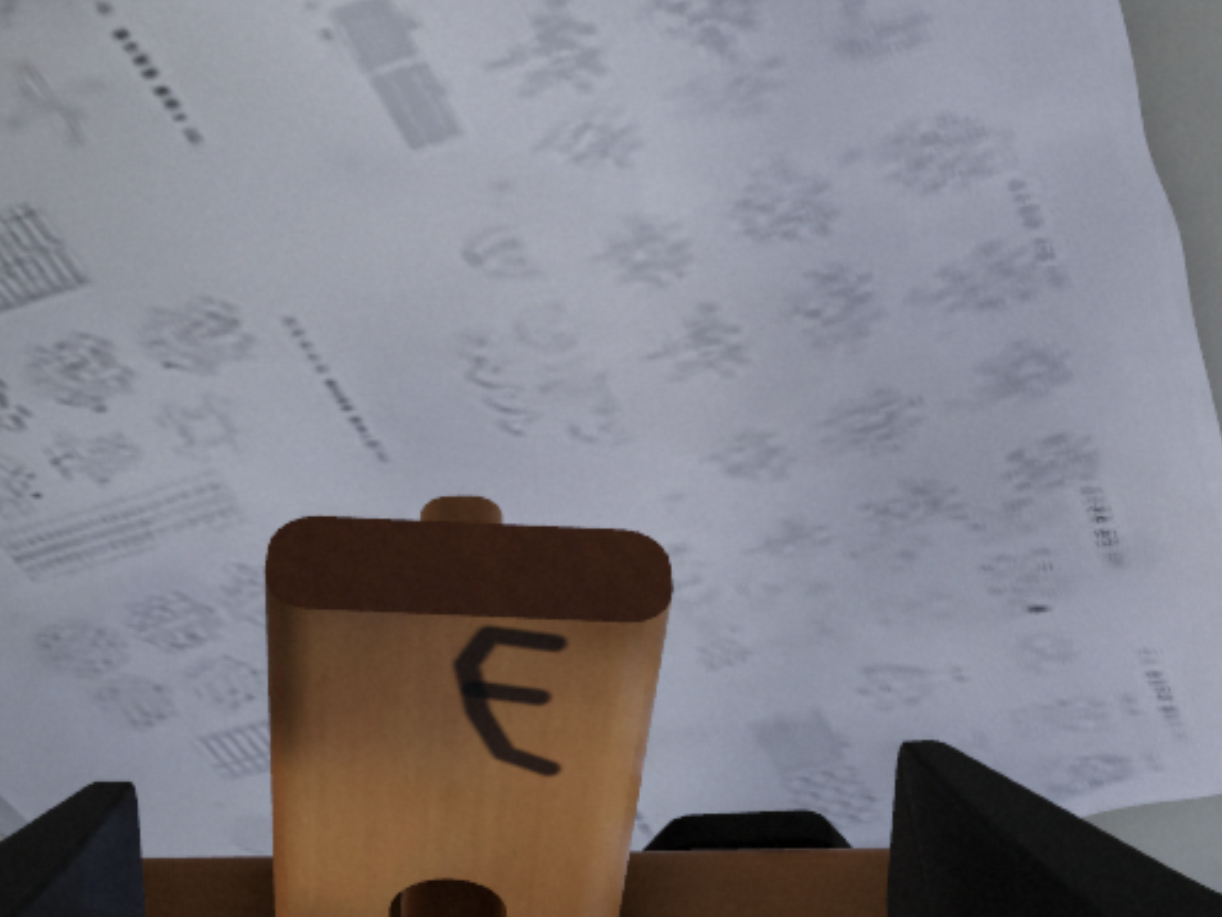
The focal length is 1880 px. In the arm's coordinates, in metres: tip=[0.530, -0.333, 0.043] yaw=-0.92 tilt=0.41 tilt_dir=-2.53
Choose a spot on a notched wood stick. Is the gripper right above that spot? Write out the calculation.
Notched wood stick: at (377, 775)
Going straight down, the gripper lands at: (516, 712)
Gap right in the image ≈ -0.010 m
Gap up in the image ≈ -0.007 m
Image right, in the arm's axes = (cos(yaw), sin(yaw)) = (cos(-0.92), sin(-0.92)) = (0.606, -0.796)
Image up, in the arm's axes = (-sin(yaw), cos(yaw)) = (0.796, 0.606)
Move = gap right × image right + gap up × image up = -0.010 × (0.606, -0.796) + (-0.007) × (0.796, 0.606) = (-0.012, 0.004) m
Goal = tip + move = (0.530, -0.333) + (-0.012, 0.004) = (0.518, -0.329) m
Distance to move = √((-0.012)² + 0.004²) = 0.013 m
Lined up (within 0.02 m)? 0.013 < 0.02, so yes
